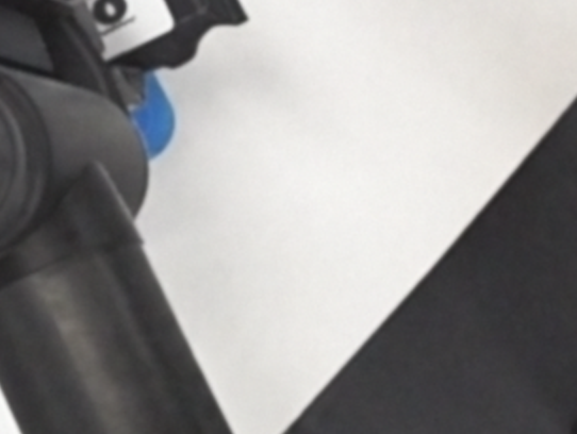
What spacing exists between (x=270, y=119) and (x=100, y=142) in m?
0.398

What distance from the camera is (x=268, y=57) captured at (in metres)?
0.852

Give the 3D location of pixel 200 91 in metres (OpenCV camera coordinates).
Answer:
(-0.064, -0.092, 0.843)

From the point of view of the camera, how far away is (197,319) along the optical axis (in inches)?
32.28

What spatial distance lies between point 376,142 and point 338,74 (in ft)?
0.188

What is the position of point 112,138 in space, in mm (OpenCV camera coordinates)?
(-72, -32, 468)

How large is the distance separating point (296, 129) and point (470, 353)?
0.573 meters

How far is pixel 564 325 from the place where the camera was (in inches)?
53.19

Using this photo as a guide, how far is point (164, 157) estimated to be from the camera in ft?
2.735

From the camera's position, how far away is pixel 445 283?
4.409 feet

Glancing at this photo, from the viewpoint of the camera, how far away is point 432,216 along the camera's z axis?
848mm

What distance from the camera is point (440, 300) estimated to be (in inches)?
52.78

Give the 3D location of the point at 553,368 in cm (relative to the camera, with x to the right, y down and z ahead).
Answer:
(30.2, 17.4, 134.3)

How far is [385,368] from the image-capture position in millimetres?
1323

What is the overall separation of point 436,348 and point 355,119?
542 millimetres

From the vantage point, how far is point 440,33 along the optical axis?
0.867m

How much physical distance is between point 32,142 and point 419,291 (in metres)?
0.981
